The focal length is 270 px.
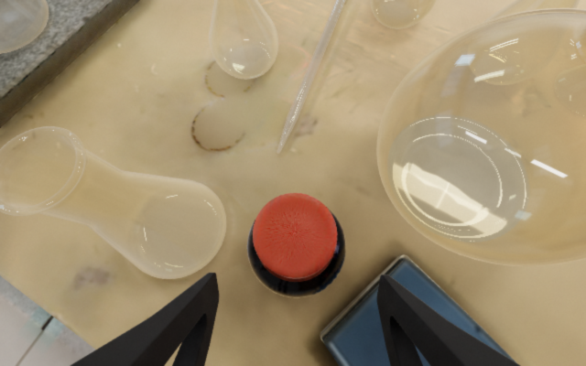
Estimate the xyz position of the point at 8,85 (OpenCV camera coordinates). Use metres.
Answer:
(-0.231, -0.079, 0.215)

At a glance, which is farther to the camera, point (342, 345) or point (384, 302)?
point (342, 345)

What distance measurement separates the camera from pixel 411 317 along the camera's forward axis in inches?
3.06

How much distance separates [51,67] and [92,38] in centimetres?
4.4

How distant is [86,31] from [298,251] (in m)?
0.294

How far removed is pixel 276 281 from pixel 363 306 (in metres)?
0.074

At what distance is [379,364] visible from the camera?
14.6 centimetres

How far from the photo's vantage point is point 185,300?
0.082m

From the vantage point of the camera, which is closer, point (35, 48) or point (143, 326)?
point (143, 326)

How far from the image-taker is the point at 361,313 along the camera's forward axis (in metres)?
0.155

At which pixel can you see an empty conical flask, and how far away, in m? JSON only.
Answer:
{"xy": [98, 191], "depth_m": 0.093}

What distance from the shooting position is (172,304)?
79mm

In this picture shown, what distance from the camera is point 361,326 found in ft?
0.501

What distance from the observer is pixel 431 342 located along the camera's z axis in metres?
0.067

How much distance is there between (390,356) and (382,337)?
6.5 centimetres

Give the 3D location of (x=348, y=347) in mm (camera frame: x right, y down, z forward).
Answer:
(31, 93, 149)

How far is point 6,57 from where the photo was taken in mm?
225

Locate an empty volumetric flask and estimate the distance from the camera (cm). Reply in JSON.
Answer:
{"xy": [242, 26], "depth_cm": 18.8}

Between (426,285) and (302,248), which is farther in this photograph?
(426,285)
